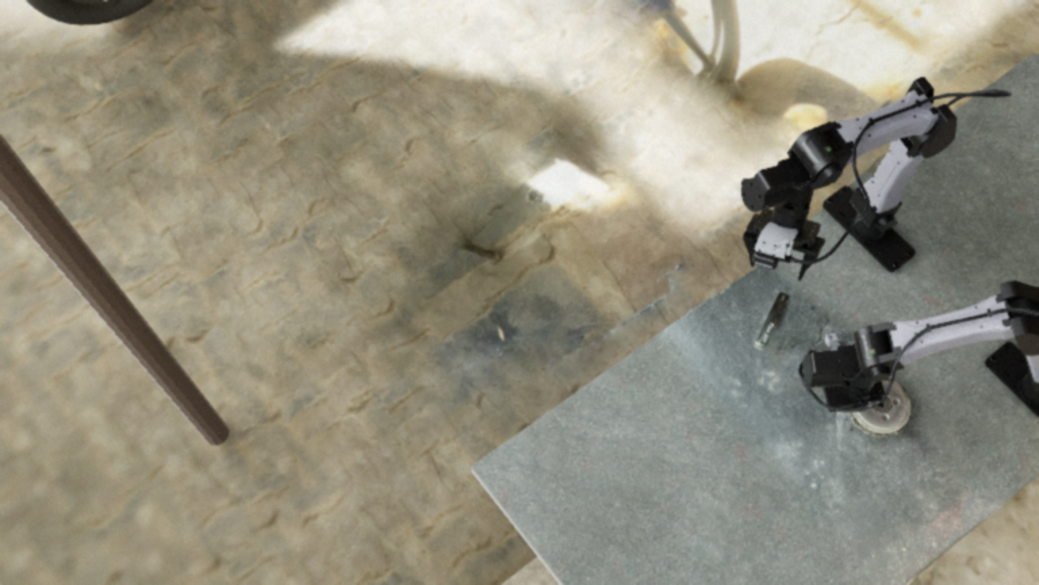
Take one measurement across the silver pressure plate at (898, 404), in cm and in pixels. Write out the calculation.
Actual size ≈ 10.1 cm
Edge pixels: (867, 429), (907, 396)
Apparent size = sqrt((907 - 867)^2 + (429 - 396)^2) = 52 px
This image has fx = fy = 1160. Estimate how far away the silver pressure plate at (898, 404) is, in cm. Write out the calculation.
Distance from the camera = focal length * actual size / apparent size = 1160 * 10.1 / 52 = 225.3 cm
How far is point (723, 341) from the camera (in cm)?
223.9
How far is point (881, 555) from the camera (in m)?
2.059
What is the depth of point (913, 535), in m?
2.073
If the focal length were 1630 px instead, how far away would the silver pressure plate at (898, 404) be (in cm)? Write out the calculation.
Distance from the camera = focal length * actual size / apparent size = 1630 * 10.1 / 52 = 316.6 cm
